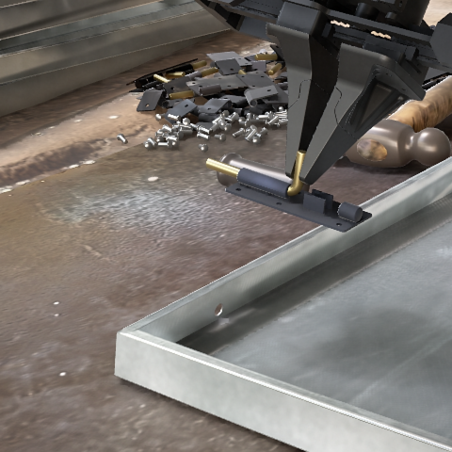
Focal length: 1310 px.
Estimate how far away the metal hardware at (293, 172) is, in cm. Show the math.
Actual span ≈ 3.3 cm
Edges: (281, 210), (302, 149)
Span in pixels = sqrt((302 - 281)^2 + (210 - 149)^2) = 65 px
Distance = focal length * actual span / span in pixels = 1310 * 3.3 / 65 = 66.5 cm
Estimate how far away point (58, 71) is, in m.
1.245
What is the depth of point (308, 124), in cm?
68.2
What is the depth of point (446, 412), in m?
0.627
